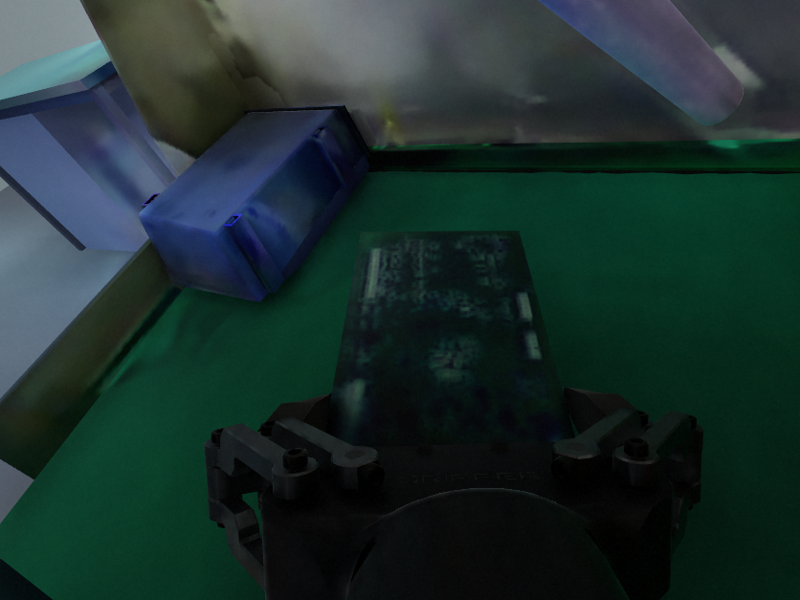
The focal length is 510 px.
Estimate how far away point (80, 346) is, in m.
0.448
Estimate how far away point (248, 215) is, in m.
0.421
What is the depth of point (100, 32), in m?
0.460
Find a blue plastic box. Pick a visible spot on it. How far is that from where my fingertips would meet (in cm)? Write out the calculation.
Where the fingertips would meet: pixel (446, 390), depth: about 23.2 cm
Blue plastic box: pixel (250, 196), depth: about 42.3 cm
Forward = object depth - fingertip depth = 42.3 - 23.2 = 19.1 cm
Right of the fingertips: about -16.2 cm
Down from the fingertips: about -12.7 cm
Total distance = sqrt(forward^2 + right^2 + down^2) = sqrt(19.1^2 + (-16.2)^2 + (-12.7)^2) = 28.1 cm
